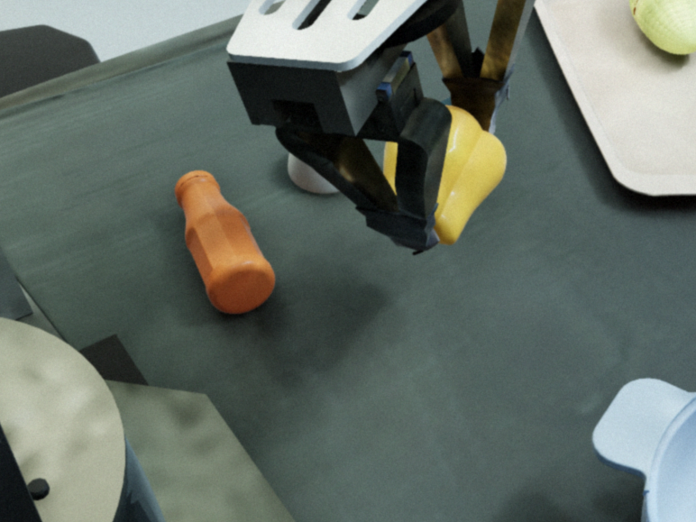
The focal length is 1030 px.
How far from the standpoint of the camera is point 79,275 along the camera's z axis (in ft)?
1.538

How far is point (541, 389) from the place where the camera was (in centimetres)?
40.9

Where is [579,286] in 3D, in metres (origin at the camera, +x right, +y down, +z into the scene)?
(0.101, 0.011, 0.449)

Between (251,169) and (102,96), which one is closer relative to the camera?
(251,169)

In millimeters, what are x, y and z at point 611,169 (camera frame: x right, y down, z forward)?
(125, -43, 485)

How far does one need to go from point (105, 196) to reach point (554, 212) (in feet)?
0.714

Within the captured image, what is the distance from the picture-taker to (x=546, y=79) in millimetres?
563

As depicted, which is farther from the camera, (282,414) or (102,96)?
(102,96)

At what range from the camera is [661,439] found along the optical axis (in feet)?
1.066

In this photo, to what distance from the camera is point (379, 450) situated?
15.45 inches

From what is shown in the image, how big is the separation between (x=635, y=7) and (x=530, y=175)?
0.139m

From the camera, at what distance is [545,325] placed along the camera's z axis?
43.3 cm

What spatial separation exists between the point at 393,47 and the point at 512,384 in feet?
0.556

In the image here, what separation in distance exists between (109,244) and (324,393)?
0.449 feet

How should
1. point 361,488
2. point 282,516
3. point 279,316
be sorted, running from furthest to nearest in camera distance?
point 279,316 → point 361,488 → point 282,516

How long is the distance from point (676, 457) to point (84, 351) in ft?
0.711

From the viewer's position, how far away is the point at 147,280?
1.523ft

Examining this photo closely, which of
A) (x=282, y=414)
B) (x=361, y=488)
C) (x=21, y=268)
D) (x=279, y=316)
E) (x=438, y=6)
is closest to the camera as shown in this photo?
(x=438, y=6)

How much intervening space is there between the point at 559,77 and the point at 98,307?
0.279 metres

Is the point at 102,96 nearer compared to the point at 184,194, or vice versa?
the point at 184,194

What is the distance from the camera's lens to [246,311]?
1.459ft

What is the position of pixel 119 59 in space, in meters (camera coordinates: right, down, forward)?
(-0.133, -0.117, 0.599)

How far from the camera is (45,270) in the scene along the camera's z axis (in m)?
0.472
